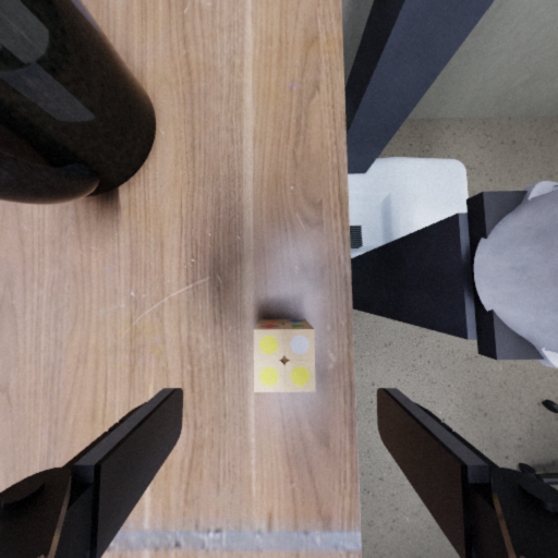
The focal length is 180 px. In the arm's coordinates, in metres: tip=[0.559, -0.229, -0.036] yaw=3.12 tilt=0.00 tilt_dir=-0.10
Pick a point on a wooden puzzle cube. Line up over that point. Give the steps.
Wooden puzzle cube: at (291, 348)
Where the gripper would land: (279, 355)
Error right in the image ≈ 0.009 m
Error up in the image ≈ 0.005 m
Image right, in the arm's axes = (cos(yaw), sin(yaw)) = (cos(3.12), sin(3.12)) = (-1.000, 0.022)
Image up, in the arm's axes = (-sin(yaw), cos(yaw)) = (-0.022, -1.000)
Move = error right × image right + error up × image up = 0.009 × (-1.000, 0.022) + 0.005 × (-0.022, -1.000) = (-0.009, -0.005) m
Target = tip + move = (0.559, -0.229) + (-0.009, -0.005) = (0.550, -0.234) m
Distance to move = √((-0.009)² + (-0.005)²) = 0.010 m
Lined up before moving (within 0.02 m)? 0.010 < 0.02, so yes
